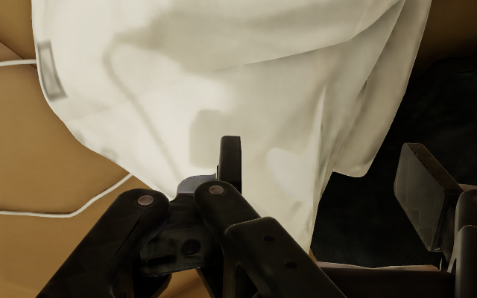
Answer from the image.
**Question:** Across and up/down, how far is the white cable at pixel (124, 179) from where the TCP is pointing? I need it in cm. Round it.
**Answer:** 15 to the left / 14 down

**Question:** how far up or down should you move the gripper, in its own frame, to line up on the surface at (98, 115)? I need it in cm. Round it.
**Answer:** 4 down

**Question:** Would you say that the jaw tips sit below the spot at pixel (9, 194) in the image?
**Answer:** no

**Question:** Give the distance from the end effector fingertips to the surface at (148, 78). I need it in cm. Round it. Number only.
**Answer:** 15

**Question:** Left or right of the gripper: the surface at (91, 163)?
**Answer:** left

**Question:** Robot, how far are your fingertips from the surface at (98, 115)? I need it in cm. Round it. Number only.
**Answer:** 21

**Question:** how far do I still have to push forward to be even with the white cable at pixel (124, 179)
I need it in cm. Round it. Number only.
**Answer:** 23

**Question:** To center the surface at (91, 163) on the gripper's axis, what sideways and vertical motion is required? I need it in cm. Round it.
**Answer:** 17 to the left / 12 down

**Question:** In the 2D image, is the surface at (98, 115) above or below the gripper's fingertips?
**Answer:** above

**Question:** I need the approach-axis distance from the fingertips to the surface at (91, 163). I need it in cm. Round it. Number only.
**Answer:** 22

